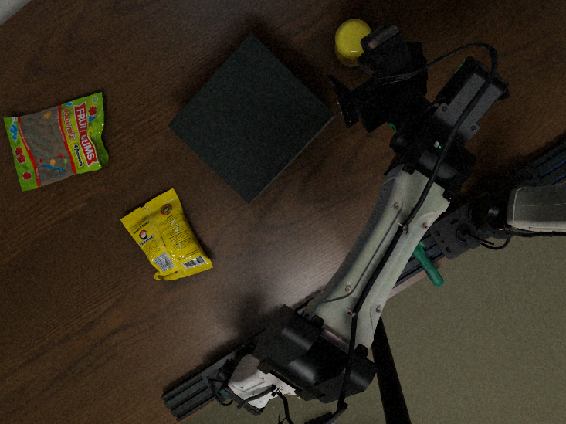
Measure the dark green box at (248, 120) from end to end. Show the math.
True span ≈ 20.1 cm
Opposite edges: (207, 164), (293, 74)
Span in the image = √((293 − 207)² + (164 − 74)²) = 124 px
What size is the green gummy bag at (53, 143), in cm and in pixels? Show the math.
True span ≈ 17.3 cm
Opposite edges: (13, 155), (102, 131)
Span in the image = √((102 − 13)² + (155 − 131)²) = 92 px
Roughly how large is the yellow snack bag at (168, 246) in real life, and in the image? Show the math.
True span ≈ 15.4 cm
Opposite edges: (146, 203), (184, 277)
Span in the image = √((184 − 146)² + (277 − 203)²) = 83 px
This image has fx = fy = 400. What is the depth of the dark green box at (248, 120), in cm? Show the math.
Distance = focal length × true span ÷ span in the image = 400 × 20.1 ÷ 124 = 64.8 cm
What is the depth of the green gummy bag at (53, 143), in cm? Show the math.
Distance = focal length × true span ÷ span in the image = 400 × 17.3 ÷ 92 = 75.2 cm
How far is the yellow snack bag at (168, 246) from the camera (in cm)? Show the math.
Distance = focal length × true span ÷ span in the image = 400 × 15.4 ÷ 83 = 74.2 cm
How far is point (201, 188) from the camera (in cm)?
75.1
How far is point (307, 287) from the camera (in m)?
0.76
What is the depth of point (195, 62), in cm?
72.5
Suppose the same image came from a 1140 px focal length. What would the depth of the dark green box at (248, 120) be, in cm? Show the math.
Distance = focal length × true span ÷ span in the image = 1140 × 20.1 ÷ 124 = 184.8 cm
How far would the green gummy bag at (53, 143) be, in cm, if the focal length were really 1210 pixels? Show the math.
Distance = focal length × true span ÷ span in the image = 1210 × 17.3 ÷ 92 = 227.5 cm
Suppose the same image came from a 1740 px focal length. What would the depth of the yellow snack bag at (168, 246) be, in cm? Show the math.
Distance = focal length × true span ÷ span in the image = 1740 × 15.4 ÷ 83 = 322.8 cm
